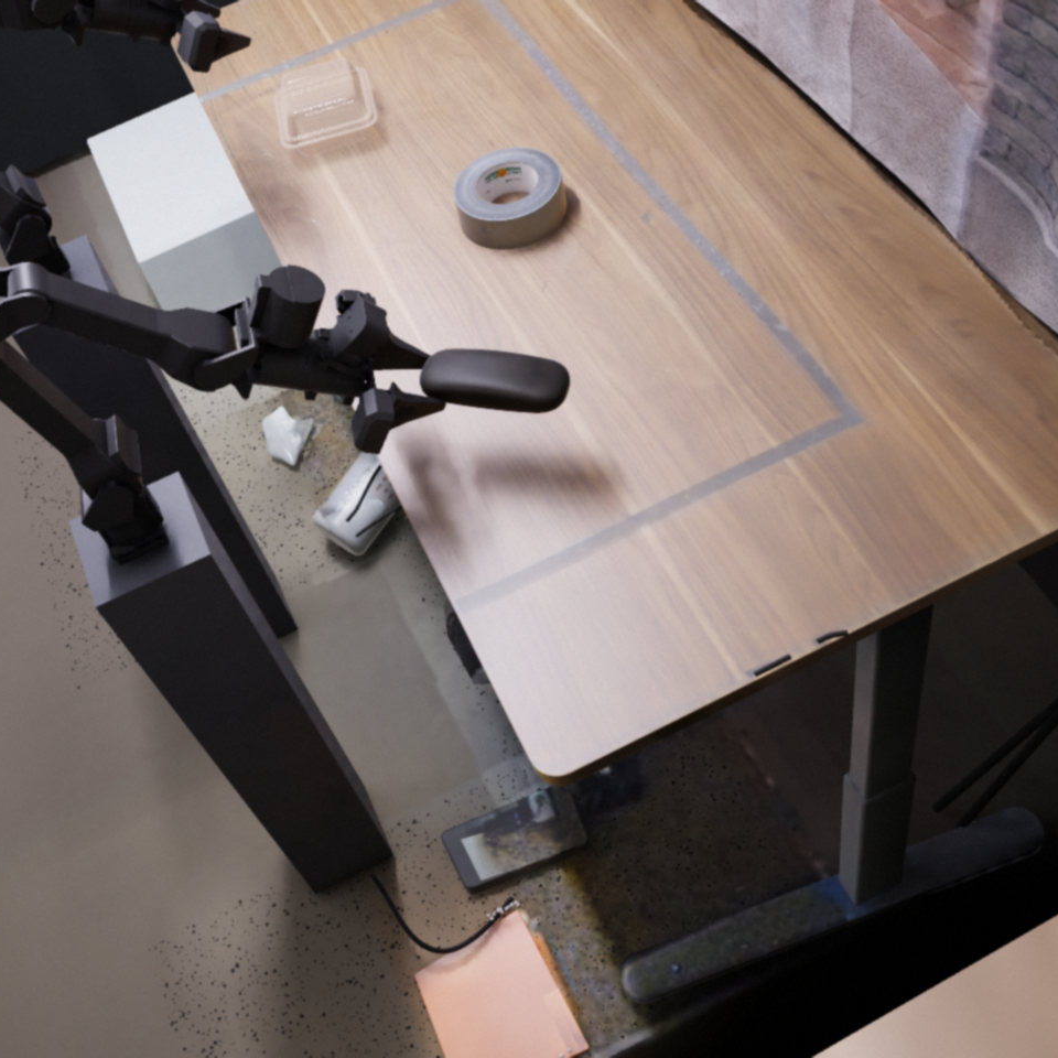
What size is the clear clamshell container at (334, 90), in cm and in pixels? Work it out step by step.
Actual span ≈ 14.3 cm
Opposite edges: (276, 119), (374, 94)
Span in the image = √((374 − 276)² + (119 − 94)²) = 101 px
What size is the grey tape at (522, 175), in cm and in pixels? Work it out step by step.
Actual span ≈ 13.7 cm
Opposite edges: (457, 210), (563, 186)
Span in the image = √((563 − 457)² + (210 − 186)²) = 109 px
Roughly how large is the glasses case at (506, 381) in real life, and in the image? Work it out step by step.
Actual span ≈ 16.4 cm
Opposite edges: (421, 370), (568, 389)
Span in the image = √((568 − 421)² + (389 − 370)²) = 148 px
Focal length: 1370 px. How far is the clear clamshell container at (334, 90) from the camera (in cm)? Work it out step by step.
Depth = focal length × actual span / span in the image = 1370 × 14.3 / 101 = 194.0 cm
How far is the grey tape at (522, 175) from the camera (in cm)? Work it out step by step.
Depth = focal length × actual span / span in the image = 1370 × 13.7 / 109 = 172.2 cm
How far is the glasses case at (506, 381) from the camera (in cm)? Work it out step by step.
Depth = focal length × actual span / span in the image = 1370 × 16.4 / 148 = 151.8 cm
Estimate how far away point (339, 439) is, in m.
2.798
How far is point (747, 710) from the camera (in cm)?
227.4
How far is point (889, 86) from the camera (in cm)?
152.5
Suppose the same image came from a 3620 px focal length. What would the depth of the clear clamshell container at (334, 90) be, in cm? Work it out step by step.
Depth = focal length × actual span / span in the image = 3620 × 14.3 / 101 = 512.5 cm
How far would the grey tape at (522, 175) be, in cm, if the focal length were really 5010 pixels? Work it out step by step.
Depth = focal length × actual span / span in the image = 5010 × 13.7 / 109 = 629.7 cm
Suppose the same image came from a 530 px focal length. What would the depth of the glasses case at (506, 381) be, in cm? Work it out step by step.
Depth = focal length × actual span / span in the image = 530 × 16.4 / 148 = 58.7 cm
